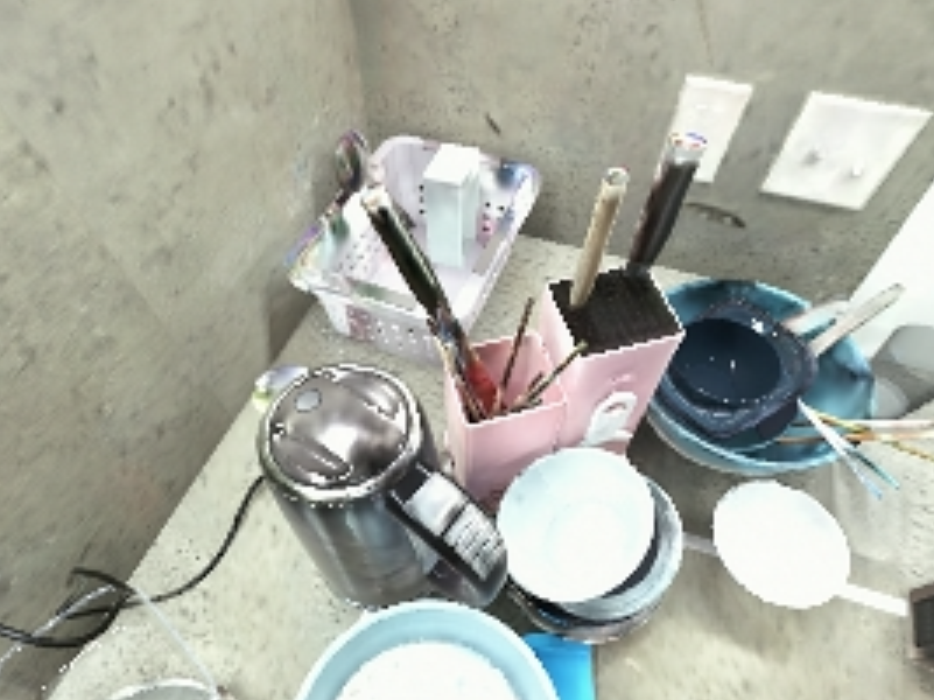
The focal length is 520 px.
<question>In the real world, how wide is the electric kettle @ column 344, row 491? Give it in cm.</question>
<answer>12.5</answer>
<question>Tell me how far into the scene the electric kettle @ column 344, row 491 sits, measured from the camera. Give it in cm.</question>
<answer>35.0</answer>
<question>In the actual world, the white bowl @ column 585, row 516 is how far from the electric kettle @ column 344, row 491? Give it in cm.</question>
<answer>27.2</answer>
